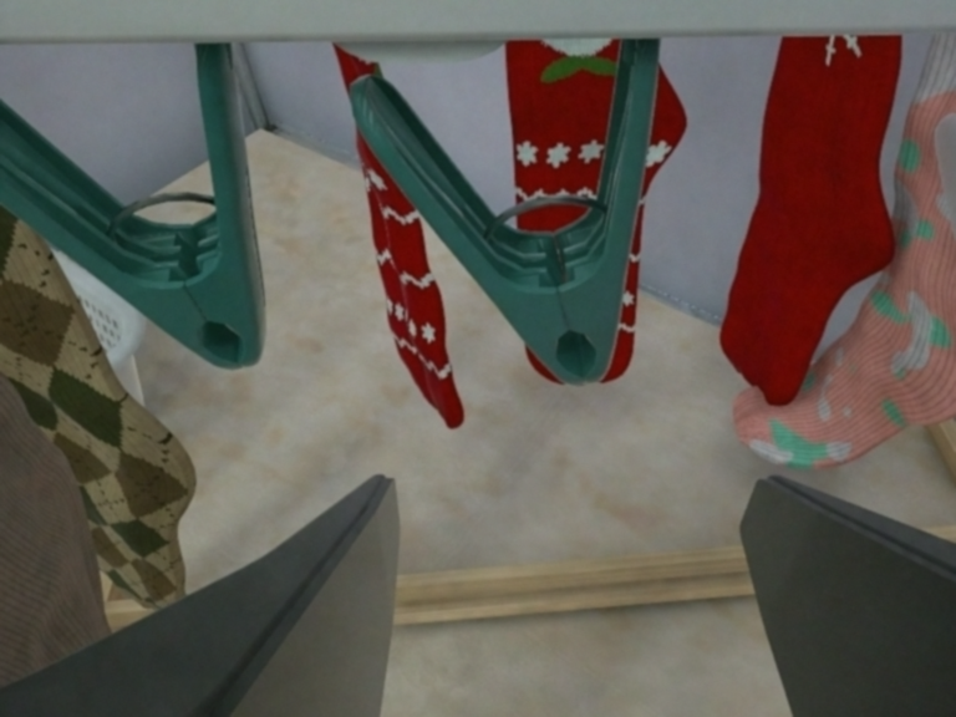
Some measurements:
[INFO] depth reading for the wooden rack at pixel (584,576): 520 millimetres
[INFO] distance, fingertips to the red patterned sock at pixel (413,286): 390 millimetres
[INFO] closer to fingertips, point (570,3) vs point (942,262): point (570,3)
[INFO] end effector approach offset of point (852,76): 301 millimetres
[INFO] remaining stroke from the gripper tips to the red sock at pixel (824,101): 311 millimetres
